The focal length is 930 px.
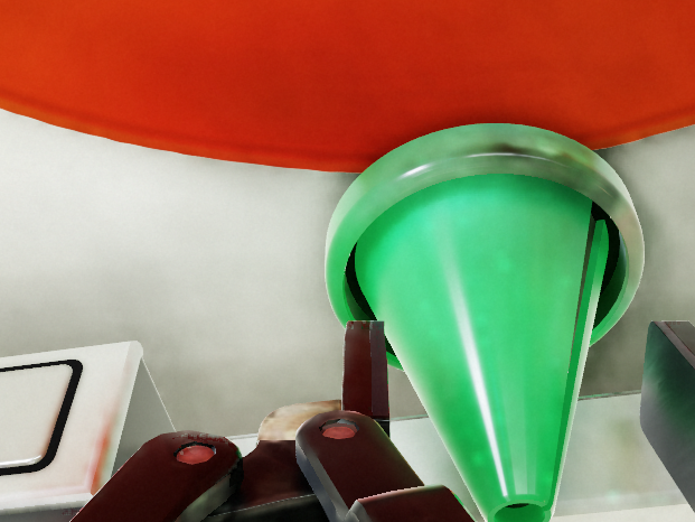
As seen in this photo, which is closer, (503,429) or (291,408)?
(291,408)

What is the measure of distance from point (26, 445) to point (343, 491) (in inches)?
3.48

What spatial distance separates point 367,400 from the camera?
0.446ft

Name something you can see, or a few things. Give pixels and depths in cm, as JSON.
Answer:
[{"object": "green cone", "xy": [532, 290], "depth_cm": 17.5}]

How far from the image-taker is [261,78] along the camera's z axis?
7.16 inches

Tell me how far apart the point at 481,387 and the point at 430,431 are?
0.126 feet

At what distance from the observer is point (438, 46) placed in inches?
6.98

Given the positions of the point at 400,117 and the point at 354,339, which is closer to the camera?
the point at 354,339

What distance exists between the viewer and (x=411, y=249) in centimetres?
18.7

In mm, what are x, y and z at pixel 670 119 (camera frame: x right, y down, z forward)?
(66, -29, 187)

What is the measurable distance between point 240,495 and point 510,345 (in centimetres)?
6.9

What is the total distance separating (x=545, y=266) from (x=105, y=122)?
0.093 metres

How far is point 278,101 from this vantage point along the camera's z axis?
18.5cm

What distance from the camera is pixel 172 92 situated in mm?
184

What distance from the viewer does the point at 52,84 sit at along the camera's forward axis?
0.183 metres

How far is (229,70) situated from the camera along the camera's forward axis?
181mm

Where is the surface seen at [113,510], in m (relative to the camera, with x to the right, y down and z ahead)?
(-0.027, 0.028, 0.106)
